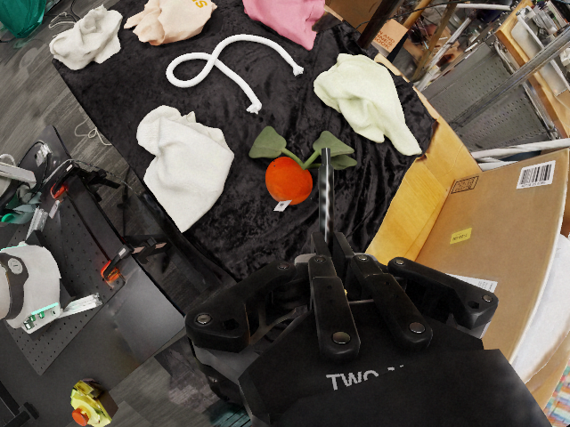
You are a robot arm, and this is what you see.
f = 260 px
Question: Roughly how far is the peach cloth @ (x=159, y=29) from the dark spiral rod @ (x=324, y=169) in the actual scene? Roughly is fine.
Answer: I get 54 cm.

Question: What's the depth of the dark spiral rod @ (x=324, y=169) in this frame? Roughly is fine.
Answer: It's 16 cm away.

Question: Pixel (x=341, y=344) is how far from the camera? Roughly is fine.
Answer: It's 7 cm away.

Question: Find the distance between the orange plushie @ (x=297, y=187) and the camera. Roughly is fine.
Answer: Somewhere near 41 cm.

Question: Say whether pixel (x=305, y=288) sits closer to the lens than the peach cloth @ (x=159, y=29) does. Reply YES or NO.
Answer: YES.

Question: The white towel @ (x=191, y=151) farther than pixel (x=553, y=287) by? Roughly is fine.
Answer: Roughly 19 cm farther from the camera.

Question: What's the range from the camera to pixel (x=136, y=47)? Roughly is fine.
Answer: About 45 cm.

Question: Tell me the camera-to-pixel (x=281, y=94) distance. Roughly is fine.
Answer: 48 cm or so.

